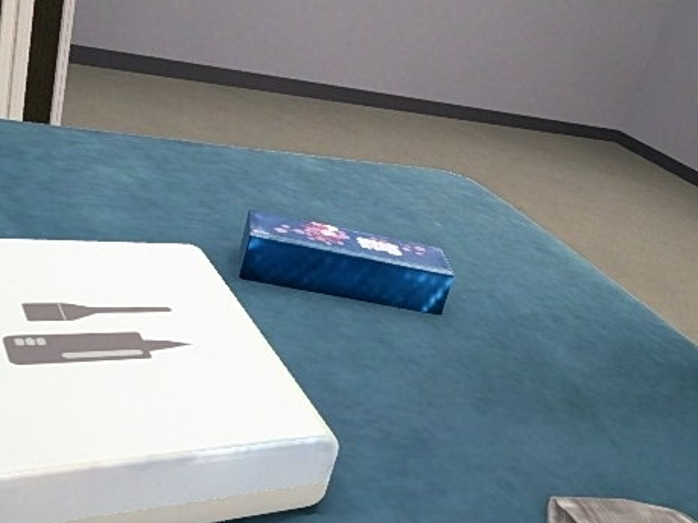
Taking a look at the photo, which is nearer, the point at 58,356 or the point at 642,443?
the point at 58,356

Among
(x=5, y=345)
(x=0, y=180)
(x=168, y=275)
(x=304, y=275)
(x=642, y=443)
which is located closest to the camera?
(x=5, y=345)

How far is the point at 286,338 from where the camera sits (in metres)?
0.562

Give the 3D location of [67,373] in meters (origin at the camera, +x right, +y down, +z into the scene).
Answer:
(-0.128, 0.051, 0.385)

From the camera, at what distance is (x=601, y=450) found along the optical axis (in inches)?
21.15

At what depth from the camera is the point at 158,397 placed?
386mm

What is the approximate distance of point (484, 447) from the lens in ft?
1.656

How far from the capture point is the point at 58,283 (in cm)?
45.4

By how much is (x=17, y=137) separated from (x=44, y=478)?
0.501 m

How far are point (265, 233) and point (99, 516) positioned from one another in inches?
11.80

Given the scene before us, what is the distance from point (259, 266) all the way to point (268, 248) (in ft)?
0.051

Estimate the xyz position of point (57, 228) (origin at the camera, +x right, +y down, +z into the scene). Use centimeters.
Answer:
(-21.1, -2.3, 61.8)

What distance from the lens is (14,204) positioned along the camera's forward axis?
63.5cm

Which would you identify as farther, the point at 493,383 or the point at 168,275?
the point at 493,383

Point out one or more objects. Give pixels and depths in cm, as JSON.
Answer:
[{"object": "white box", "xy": [46, 435], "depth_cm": 34.3}, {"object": "long blue box", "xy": [324, 272], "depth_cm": 62.8}]

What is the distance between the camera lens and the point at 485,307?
2.280 feet

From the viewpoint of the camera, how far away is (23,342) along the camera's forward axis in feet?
1.304

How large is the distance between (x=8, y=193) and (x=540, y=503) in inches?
17.74
